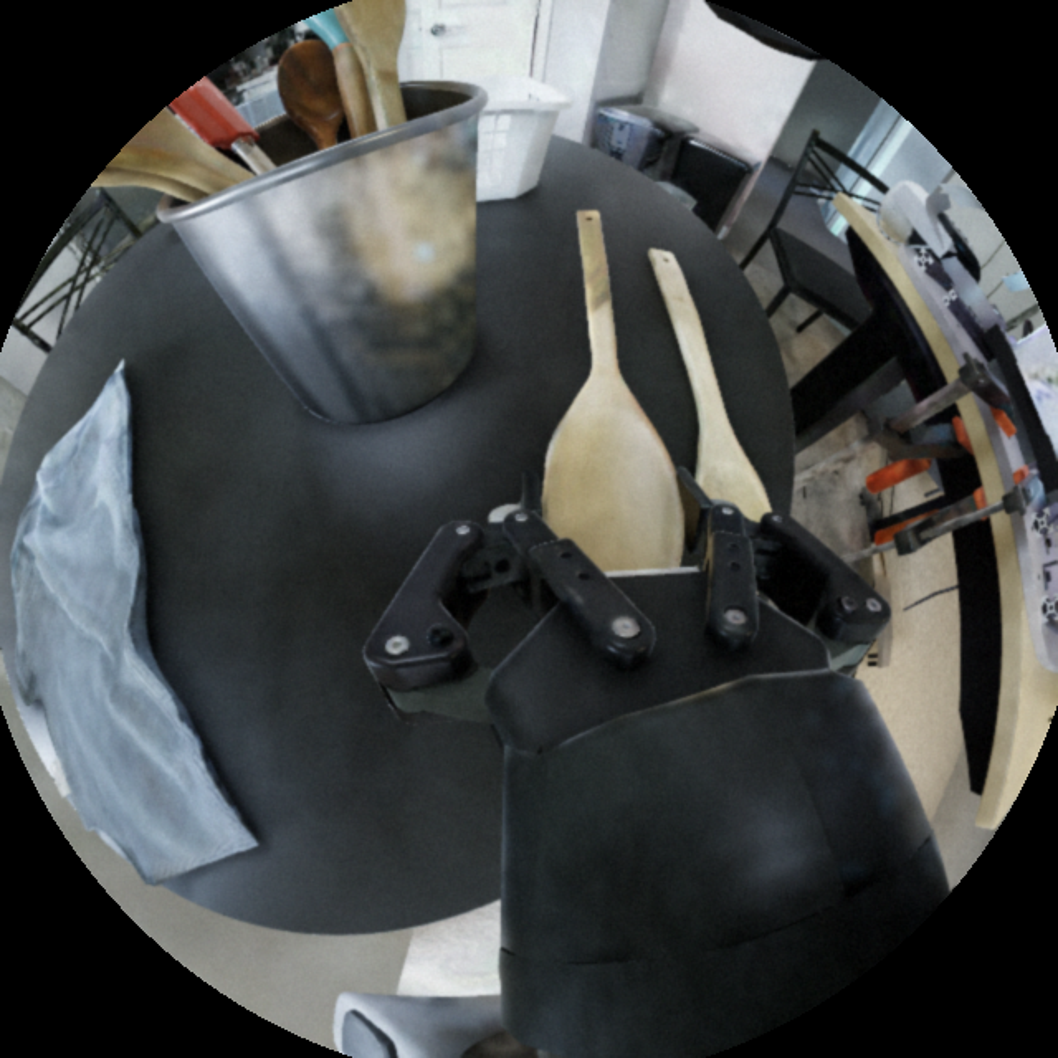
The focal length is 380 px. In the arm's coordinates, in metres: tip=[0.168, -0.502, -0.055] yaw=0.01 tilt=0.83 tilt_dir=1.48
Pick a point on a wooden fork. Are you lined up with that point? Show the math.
Wooden fork: at (734, 483)
Where the gripper would land, going straight down: (585, 510)
Offset right in the picture ~ 0.095 m
Offset up in the picture ~ 0.016 m
Picture right, in the arm's axes = (cos(yaw), sin(yaw)) = (cos(0.01), sin(0.01)) = (1.000, 0.010)
Picture up, in the arm's axes = (-sin(yaw), cos(yaw)) = (-0.010, 1.000)
Move = offset right * picture right + offset up * picture up = 0.095 * (1.000, 0.010) + 0.016 * (-0.010, 1.000) = (0.095, 0.017) m
Target = tip + move = (0.168, -0.502) + (0.095, 0.017) = (0.263, -0.485) m
Length of the move = sqrt(0.095**2 + 0.017**2) = 0.097 m
Lined up (within 0.02 m)? 0.097 >= 0.02, so no
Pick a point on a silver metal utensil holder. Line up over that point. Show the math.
Silver metal utensil holder: at (397, 319)
Where the gripper would land, going straight down: (585, 510)
Offset right in the picture ~ -0.091 m
Offset up in the picture ~ 0.063 m
Picture right, in the arm's axes = (cos(yaw), sin(yaw)) = (cos(0.01), sin(0.01)) = (1.000, 0.010)
Picture up, in the arm's axes = (-sin(yaw), cos(yaw)) = (-0.010, 1.000)
Move = offset right * picture right + offset up * picture up = -0.091 * (1.000, 0.010) + 0.063 * (-0.010, 1.000) = (-0.092, 0.062) m
Target = tip + move = (0.168, -0.502) + (-0.092, 0.062) = (0.076, -0.440) m
Length of the move = sqrt((-0.092)**2 + 0.062**2) = 0.111 m
Lined up before moving (within 0.02 m)? 0.111 >= 0.02, so no
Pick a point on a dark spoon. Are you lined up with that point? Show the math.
Dark spoon: at (329, 142)
Where the gripper would land, going straight down: (585, 510)
Offset right in the picture ~ -0.137 m
Offset up in the picture ~ 0.154 m
Picture right, in the arm's axes = (cos(yaw), sin(yaw)) = (cos(0.01), sin(0.01)) = (1.000, 0.010)
Picture up, in the arm's axes = (-sin(yaw), cos(yaw)) = (-0.010, 1.000)
Move = offset right * picture right + offset up * picture up = -0.137 * (1.000, 0.010) + 0.154 * (-0.010, 1.000) = (-0.139, 0.153) m
Target = tip + move = (0.168, -0.502) + (-0.139, 0.153) = (0.029, -0.349) m
Length of the move = sqrt((-0.139)**2 + 0.153**2) = 0.207 m
Lined up (within 0.02 m)? 0.207 >= 0.02, so no
